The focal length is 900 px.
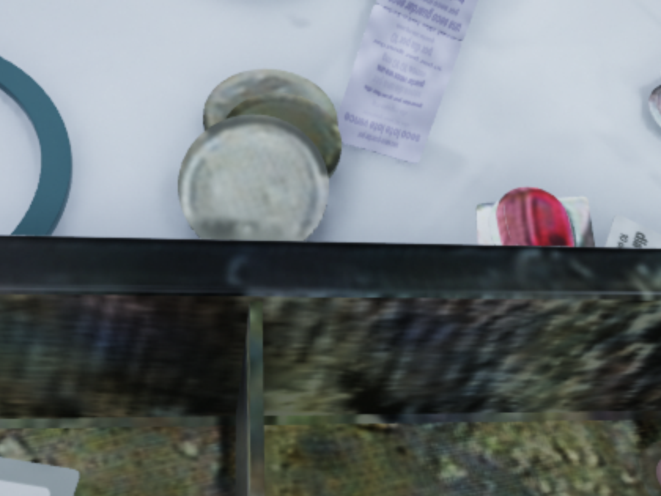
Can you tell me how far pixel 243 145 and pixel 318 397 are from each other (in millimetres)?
45

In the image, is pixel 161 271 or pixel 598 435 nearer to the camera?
pixel 161 271

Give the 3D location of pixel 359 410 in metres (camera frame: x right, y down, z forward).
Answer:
(0.004, 0.023, 0.126)

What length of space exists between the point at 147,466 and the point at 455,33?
0.101m

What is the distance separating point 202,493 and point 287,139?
2.27 inches

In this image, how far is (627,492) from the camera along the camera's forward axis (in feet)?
0.412

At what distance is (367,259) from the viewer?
0.346 ft

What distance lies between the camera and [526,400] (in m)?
0.127

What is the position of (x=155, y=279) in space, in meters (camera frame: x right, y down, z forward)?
(-0.019, 0.004, 0.101)

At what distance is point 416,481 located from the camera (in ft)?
0.405

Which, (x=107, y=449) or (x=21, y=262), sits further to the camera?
(x=107, y=449)

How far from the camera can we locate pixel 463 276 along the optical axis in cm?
10.6

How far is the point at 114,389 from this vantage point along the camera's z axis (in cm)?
11.7

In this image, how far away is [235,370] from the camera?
11.5cm

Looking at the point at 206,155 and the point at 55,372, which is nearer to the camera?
the point at 55,372

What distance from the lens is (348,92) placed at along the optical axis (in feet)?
0.537

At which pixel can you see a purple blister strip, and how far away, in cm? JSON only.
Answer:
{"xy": [394, 92], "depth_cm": 16.5}

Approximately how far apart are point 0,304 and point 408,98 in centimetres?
8.8

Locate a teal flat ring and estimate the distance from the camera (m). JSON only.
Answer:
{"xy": [41, 107], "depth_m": 0.153}
